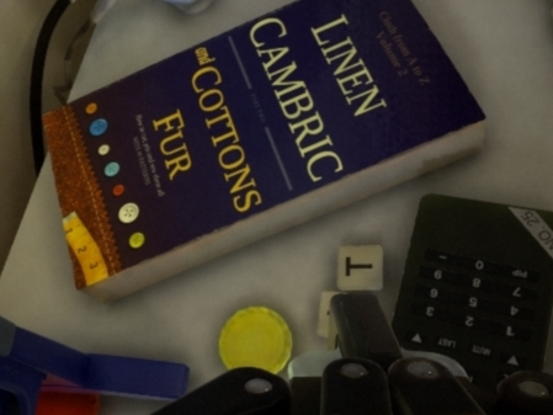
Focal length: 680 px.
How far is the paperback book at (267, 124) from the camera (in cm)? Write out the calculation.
Real span: about 19.0 cm
Edge pixels: (60, 209), (445, 52)
Span in pixels = sqrt((445 - 60)^2 + (209 - 52)^2) = 416 px
Depth = focal length * real span / span in pixels = 680 * 19.0 / 416 = 31.1 cm
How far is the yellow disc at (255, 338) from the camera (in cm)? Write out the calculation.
Real span: about 3.2 cm
Edge pixels: (220, 335), (291, 342)
Span in pixels = sqrt((291 - 220)^2 + (342 - 335)^2) = 71 px
Depth = focal length * real span / span in pixels = 680 * 3.2 / 71 = 30.6 cm
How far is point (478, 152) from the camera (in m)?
0.307
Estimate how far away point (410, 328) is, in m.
0.256
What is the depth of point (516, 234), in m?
0.260
